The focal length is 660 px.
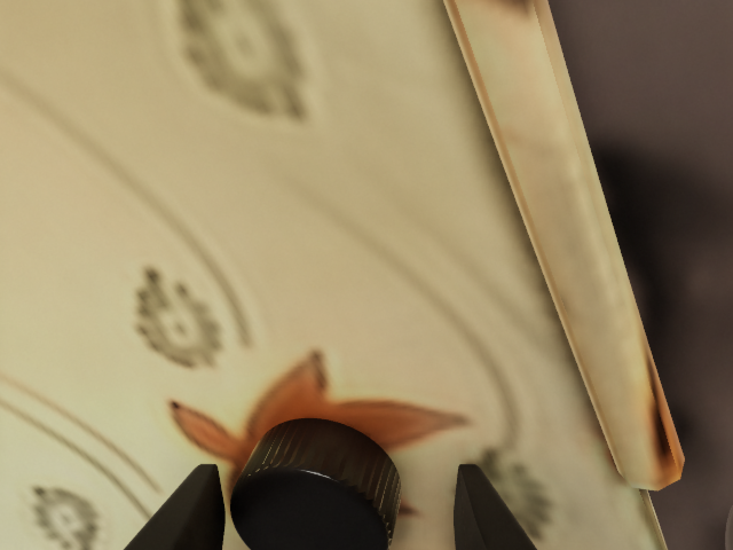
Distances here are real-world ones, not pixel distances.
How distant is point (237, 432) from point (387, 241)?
0.171 feet

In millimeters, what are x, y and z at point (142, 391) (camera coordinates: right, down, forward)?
(-40, 21, 119)

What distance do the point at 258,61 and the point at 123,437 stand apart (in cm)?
8.0

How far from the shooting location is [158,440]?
4.92 inches

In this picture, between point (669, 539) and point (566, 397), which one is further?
point (669, 539)

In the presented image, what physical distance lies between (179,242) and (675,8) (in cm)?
7.4

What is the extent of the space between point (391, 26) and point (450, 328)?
0.143 feet

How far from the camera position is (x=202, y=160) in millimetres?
90

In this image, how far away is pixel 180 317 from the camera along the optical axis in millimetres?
108

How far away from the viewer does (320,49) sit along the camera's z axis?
2.99 inches

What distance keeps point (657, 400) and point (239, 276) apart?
0.200 ft

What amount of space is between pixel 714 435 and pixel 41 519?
134mm

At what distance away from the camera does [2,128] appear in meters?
0.092

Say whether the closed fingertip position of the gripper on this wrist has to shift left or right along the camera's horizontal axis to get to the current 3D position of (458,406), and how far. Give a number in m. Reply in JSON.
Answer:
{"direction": "right", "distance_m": 0.019}

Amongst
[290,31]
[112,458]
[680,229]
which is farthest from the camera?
[112,458]

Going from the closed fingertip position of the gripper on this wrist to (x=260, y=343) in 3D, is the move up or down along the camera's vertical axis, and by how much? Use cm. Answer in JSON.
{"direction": "up", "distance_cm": 2.5}

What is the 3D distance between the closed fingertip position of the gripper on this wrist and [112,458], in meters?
0.048

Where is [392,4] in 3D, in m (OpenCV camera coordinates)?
(0.003, -0.028, 0.069)

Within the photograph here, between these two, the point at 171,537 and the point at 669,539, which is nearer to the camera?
the point at 171,537

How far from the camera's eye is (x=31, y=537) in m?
0.141

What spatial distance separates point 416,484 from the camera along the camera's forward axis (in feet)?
0.390

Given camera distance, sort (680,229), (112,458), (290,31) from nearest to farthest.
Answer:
(290,31) < (680,229) < (112,458)

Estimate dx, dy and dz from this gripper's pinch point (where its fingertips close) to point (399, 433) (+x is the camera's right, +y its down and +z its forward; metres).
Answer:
(0.010, -0.009, 0.000)

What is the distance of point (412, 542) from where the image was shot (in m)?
0.127

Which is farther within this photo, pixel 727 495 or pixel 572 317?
pixel 727 495

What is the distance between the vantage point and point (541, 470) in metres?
0.107

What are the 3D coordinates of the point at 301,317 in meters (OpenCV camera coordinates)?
(-0.010, 0.007, 0.103)
